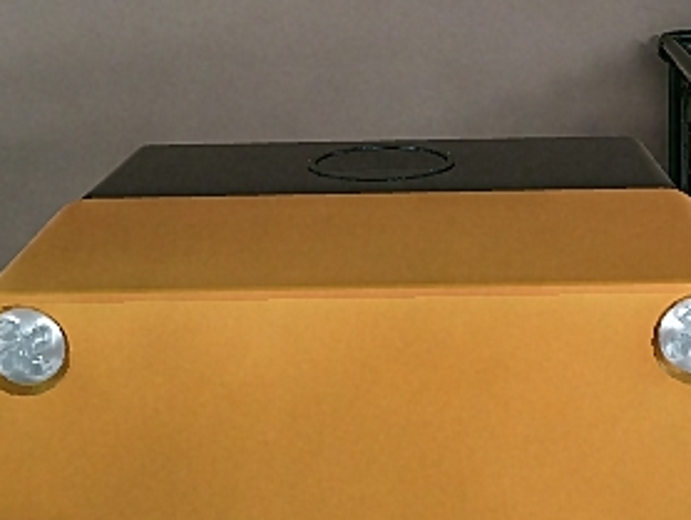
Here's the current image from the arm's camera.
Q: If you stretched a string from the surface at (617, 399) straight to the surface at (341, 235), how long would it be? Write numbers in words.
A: Thirty-two millimetres
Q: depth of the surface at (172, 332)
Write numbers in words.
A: One hundred twenty-four millimetres
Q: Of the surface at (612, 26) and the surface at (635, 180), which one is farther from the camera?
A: The surface at (612, 26)
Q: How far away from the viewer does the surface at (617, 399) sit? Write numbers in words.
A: One hundred twenty-three millimetres
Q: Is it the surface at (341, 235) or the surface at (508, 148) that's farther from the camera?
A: The surface at (508, 148)
